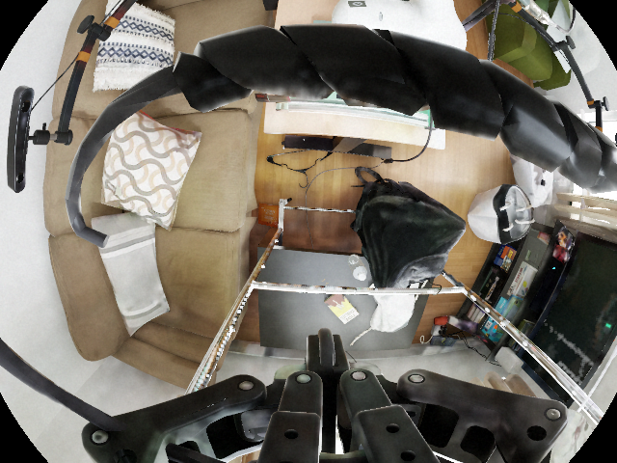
How far does the camera sit from the wavy patterned pillow at pixel 138,183, in inches?

31.5

How far does the camera sit from the dark garment at pixel 396,213, in inches?

39.4

How far does the camera sit from the clear plastic water bottle at pixel 355,266, in inches?

36.7

How far does the camera sit from the clothes rack at pixel 204,366, in inches?

12.7

How far does the camera sit from the grey striped pillow at pixel 139,255, in inches?

37.7

How far does the camera sit from the basket at pixel 497,222, in inches?

44.3

what depth is the spot at pixel 241,214 at
[inches]

41.9

Which sits in front relative to the camera, the spot at pixel 375,40 or the spot at pixel 110,230?

spot at pixel 375,40

